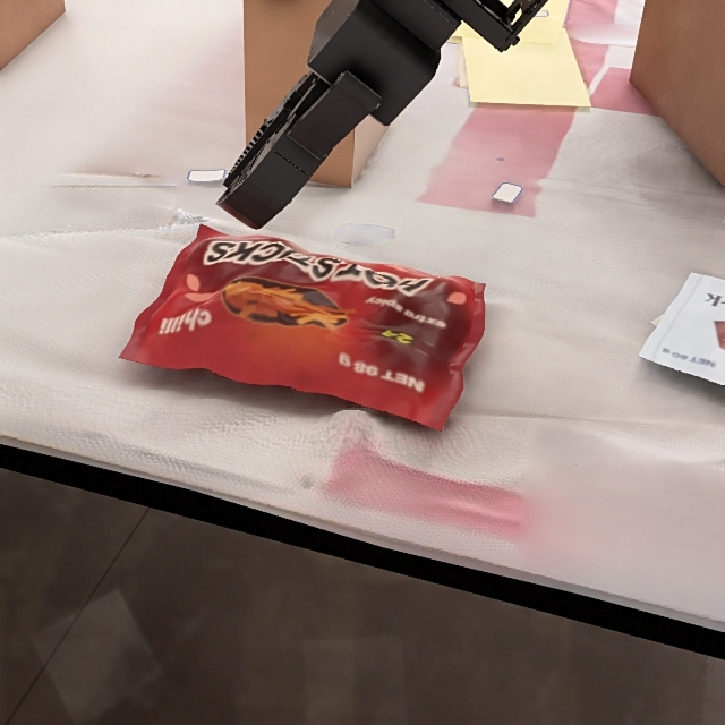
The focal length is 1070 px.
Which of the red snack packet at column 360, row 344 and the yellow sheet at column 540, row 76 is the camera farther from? the yellow sheet
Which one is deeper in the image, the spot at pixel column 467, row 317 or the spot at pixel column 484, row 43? the spot at pixel column 484, row 43
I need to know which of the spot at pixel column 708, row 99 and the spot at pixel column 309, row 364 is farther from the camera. the spot at pixel column 708, row 99
